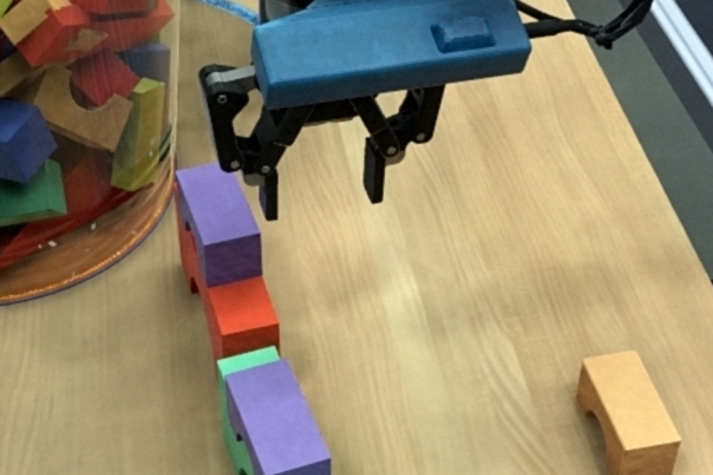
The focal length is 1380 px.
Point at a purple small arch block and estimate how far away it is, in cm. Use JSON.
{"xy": [220, 252], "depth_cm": 85.2}
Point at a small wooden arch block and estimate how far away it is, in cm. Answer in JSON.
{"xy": [643, 454], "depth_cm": 82.3}
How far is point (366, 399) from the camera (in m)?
0.896
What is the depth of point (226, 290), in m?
0.867
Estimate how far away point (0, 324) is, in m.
0.947
